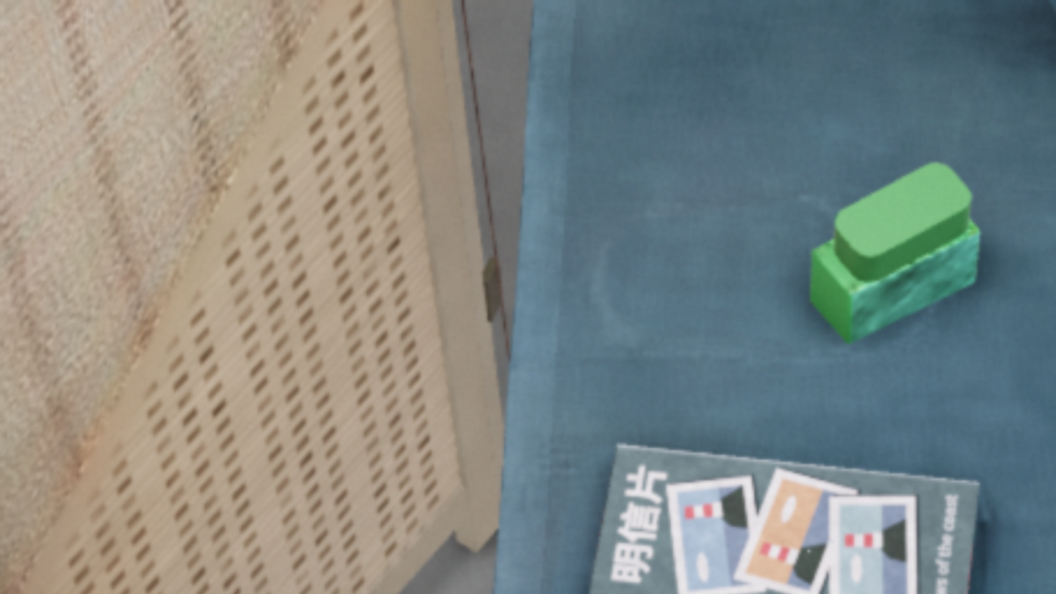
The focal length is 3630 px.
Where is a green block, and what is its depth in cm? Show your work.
Pixel: (880, 267)
Opposite edges: (810, 293), (970, 213)
Size in the image = √((970 − 810)² + (293 − 213)²) = 179 px
Actual size ≈ 7.7 cm
Depth = focal length × actual size / size in the image = 3630 × 7.7 / 179 = 156.2 cm
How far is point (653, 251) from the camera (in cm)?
155.7
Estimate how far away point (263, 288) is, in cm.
193.3
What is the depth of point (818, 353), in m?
1.525
